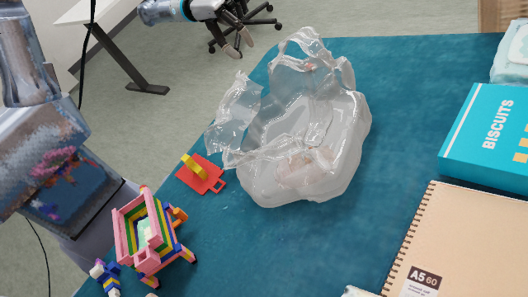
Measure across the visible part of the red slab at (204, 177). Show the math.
Real size ≈ 11.1 cm
Edge pixels: (180, 159), (220, 189)
Apparent size = √((220 − 180)² + (189 − 159)²) = 50 px
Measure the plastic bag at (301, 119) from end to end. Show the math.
Real size ≈ 29.7 cm
Edge pixels: (240, 183), (352, 68)
Apparent size = √((352 − 240)² + (183 − 68)²) = 161 px
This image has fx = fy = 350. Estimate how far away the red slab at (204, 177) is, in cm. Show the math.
Distance from the camera = focal length × real size ÷ apparent size = 350 × 11.1 ÷ 50 = 77.7 cm
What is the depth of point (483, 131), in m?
0.52
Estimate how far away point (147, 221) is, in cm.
66.1
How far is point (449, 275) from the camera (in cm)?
44.9
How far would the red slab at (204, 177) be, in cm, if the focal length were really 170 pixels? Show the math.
Distance from the camera = focal length × real size ÷ apparent size = 170 × 11.1 ÷ 50 = 37.7 cm
